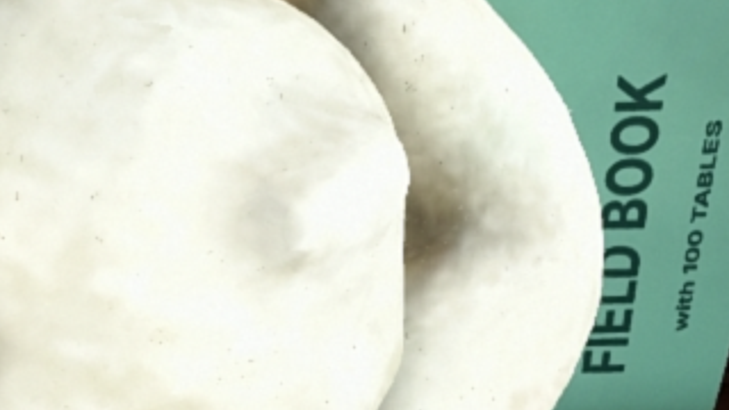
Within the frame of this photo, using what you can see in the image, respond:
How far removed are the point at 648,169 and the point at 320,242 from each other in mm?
276

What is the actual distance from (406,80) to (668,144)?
236 millimetres

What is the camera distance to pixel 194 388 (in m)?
0.146

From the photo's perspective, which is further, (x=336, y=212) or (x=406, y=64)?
(x=406, y=64)

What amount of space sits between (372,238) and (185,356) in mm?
24

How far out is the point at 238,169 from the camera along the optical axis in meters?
0.144

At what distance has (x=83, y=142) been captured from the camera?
5.51 inches

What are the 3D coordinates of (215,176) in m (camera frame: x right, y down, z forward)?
(-0.015, -0.003, 0.143)

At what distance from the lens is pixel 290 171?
0.143 m

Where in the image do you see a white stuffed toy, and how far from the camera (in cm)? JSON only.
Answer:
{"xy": [64, 281], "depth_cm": 13.8}

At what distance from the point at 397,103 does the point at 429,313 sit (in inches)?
1.07

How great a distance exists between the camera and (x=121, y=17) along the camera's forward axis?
0.476 feet

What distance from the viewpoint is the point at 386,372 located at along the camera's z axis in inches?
6.86

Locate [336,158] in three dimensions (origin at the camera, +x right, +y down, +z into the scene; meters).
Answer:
(-0.003, -0.005, 0.144)

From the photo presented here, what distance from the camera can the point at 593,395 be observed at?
1.470 feet

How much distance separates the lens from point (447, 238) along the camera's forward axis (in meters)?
0.193
